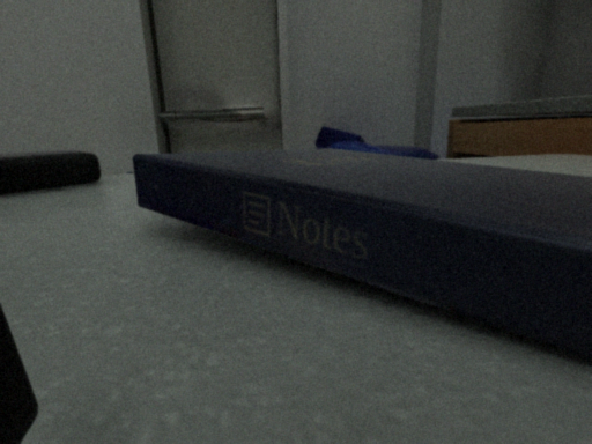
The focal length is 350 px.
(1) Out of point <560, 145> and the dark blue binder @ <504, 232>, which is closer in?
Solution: the dark blue binder @ <504, 232>
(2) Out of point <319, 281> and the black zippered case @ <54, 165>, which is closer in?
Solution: point <319, 281>
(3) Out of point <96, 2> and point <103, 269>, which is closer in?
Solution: point <103, 269>
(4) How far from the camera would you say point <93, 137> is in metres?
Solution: 1.847 m
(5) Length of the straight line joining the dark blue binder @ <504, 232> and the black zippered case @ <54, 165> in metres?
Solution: 0.517 m
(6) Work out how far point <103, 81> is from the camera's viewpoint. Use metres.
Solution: 1.780 m
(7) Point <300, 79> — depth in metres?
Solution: 1.855 m
